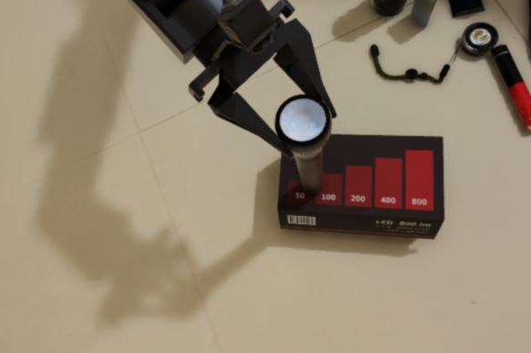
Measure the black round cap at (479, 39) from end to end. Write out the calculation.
Physical span ≈ 5.3 cm
Edges: (479, 22), (479, 56)
Apparent span = 56 - 22 = 34 px
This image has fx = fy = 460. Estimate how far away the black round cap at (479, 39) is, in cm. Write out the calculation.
Depth = focal length × physical span / apparent span = 460 × 5.3 / 34 = 71.7 cm
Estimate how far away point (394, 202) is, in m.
0.59
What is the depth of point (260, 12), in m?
0.29
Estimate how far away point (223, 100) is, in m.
0.38
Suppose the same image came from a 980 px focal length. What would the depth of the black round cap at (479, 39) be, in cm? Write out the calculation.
Depth = focal length × physical span / apparent span = 980 × 5.3 / 34 = 152.8 cm
